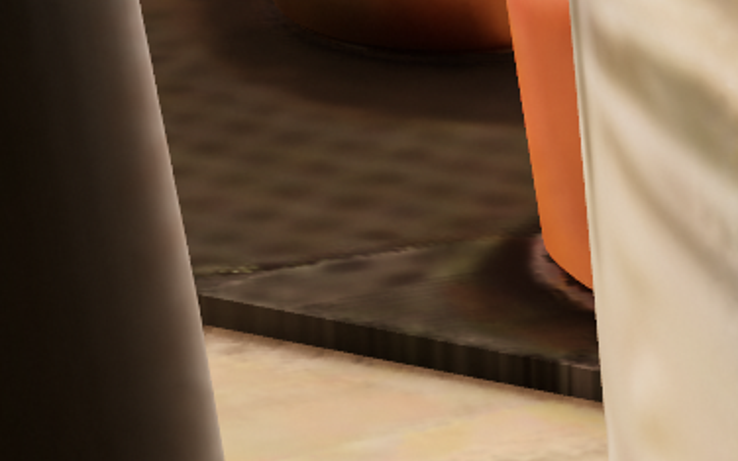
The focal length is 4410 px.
Operator: What's the camera depth reading for the spot at pixel 430,12 in cm?
Robot: About 61.0 cm.
Operator: What's the depth to the spot at pixel 105,40 in cm?
Robot: About 34.8 cm.
Operator: What's the camera depth reading for the spot at pixel 209,381 in cm?
Robot: About 37.4 cm.
Operator: How much is the distance from the spot at pixel 177,452 to the spot at pixel 140,193 in cm?
Robot: About 2.2 cm.
Operator: Range to the spot at pixel 140,193 in cm?
Robot: About 35.4 cm.
